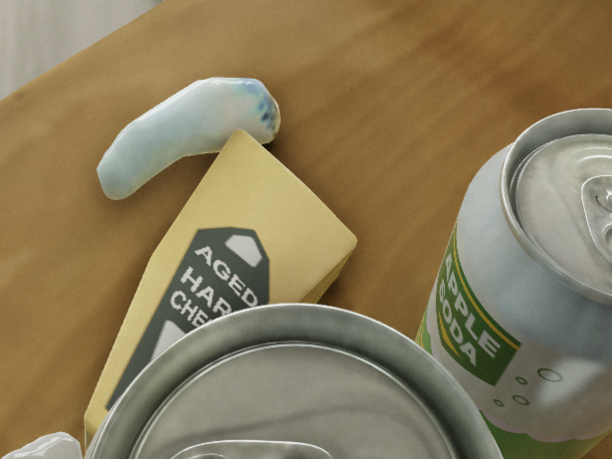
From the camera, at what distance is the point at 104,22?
43.75 inches

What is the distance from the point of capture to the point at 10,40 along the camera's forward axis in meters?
1.09

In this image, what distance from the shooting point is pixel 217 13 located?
35.2cm

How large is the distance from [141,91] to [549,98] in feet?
0.60

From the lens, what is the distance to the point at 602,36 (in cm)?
33.8

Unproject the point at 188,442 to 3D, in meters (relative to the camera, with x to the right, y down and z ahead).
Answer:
(-0.016, 0.029, 0.103)

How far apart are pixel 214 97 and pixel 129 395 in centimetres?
20.0

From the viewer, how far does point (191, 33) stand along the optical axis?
34.5 centimetres

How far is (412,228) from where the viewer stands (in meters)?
0.31

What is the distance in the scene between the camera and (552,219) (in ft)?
0.56

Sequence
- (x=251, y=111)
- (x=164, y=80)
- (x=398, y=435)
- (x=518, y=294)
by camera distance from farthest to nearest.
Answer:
(x=164, y=80), (x=251, y=111), (x=518, y=294), (x=398, y=435)

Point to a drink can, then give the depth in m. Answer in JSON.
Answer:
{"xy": [610, 211], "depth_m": 0.174}

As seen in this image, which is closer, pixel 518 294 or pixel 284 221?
pixel 518 294

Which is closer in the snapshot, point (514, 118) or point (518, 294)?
point (518, 294)

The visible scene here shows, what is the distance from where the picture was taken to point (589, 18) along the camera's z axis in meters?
0.34

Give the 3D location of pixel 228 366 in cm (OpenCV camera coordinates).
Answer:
(-1.1, 2.0, 10.9)

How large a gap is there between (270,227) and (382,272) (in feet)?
0.17

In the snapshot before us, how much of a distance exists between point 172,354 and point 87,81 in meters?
0.25
